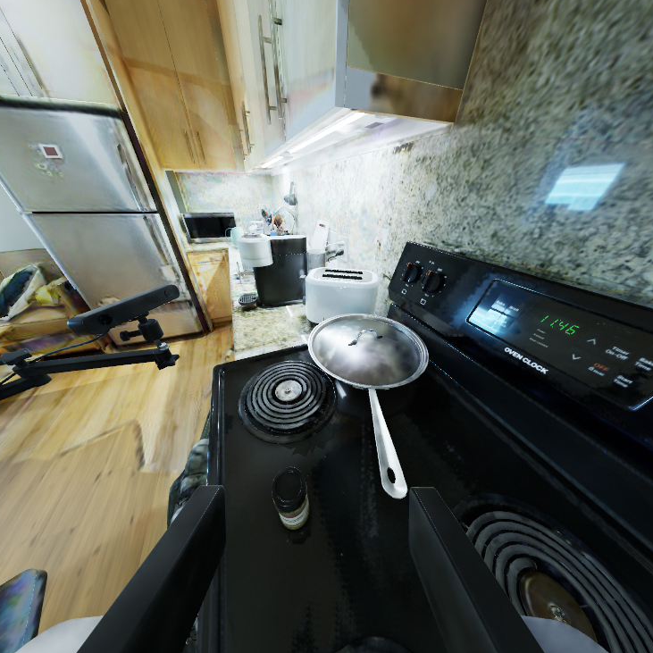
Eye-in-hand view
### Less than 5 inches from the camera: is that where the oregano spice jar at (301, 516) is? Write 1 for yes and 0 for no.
0

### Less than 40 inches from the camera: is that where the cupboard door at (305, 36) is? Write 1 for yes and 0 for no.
1

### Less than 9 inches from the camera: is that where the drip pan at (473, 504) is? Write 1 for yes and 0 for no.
0

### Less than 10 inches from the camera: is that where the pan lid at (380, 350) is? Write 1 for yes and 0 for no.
0

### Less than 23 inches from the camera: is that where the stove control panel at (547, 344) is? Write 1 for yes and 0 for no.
1

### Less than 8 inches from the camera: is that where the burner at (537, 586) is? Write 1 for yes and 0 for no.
0

